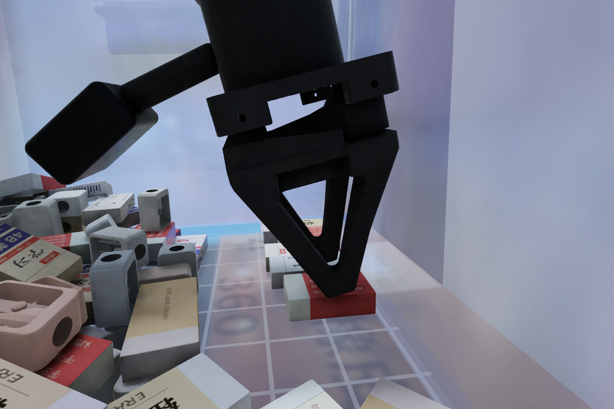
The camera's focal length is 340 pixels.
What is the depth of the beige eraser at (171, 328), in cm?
12.1
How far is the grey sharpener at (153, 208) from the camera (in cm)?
24.5
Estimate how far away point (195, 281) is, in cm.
16.3
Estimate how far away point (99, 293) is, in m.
0.14
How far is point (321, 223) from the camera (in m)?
0.28
